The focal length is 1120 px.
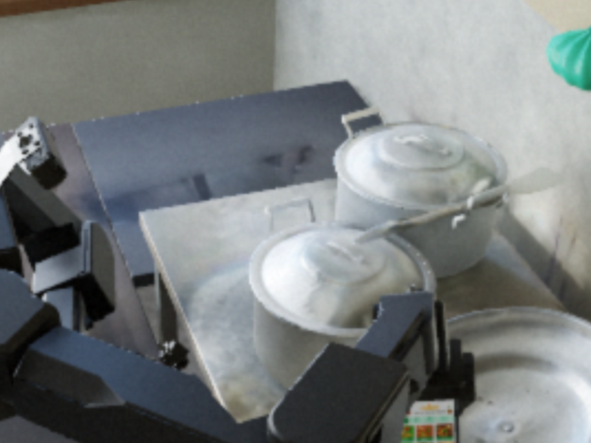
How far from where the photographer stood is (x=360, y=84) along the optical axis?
276.3 cm

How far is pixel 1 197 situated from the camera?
119.5 cm

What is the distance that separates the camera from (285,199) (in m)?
2.061

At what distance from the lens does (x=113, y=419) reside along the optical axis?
38.28 inches

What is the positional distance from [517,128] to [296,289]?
69.2cm

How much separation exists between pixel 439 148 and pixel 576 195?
291 mm

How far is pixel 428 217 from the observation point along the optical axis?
5.473 feet

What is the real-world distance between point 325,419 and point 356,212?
86.1 cm

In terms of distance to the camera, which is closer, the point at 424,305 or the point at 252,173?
the point at 424,305

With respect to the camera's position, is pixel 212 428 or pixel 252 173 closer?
pixel 212 428

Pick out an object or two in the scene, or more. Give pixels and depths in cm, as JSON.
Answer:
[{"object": "domed lid", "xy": [464, 166], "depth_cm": 176.7}]

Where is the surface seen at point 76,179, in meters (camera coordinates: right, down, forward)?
(-0.475, -0.091, 2.414)

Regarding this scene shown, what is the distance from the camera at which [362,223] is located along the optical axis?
175.0cm

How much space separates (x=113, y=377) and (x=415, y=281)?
28.51 inches

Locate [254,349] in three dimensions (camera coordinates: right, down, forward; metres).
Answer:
(-0.063, 0.198, 1.726)

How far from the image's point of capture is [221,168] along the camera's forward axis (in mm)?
2460

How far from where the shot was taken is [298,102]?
2703 mm
